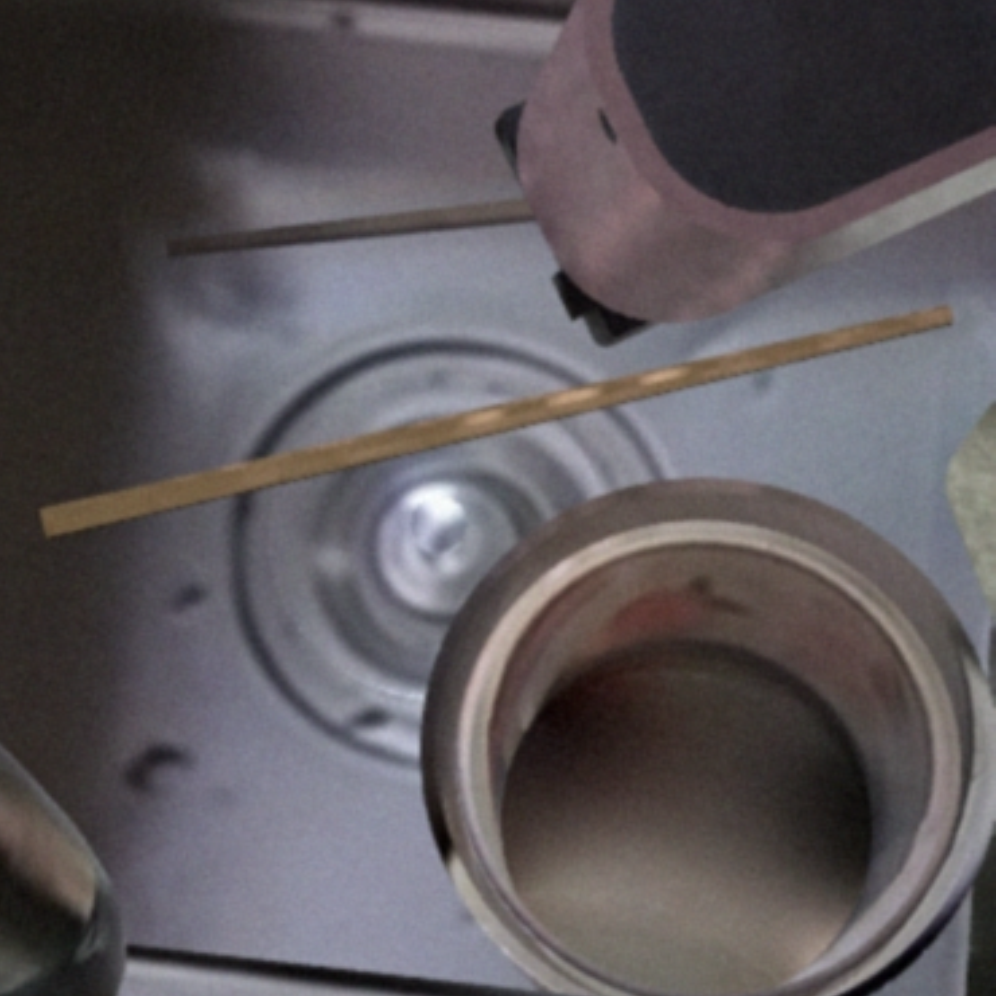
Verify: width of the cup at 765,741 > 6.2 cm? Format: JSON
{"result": true}
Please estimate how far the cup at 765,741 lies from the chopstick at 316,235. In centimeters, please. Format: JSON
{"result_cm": 17.2}
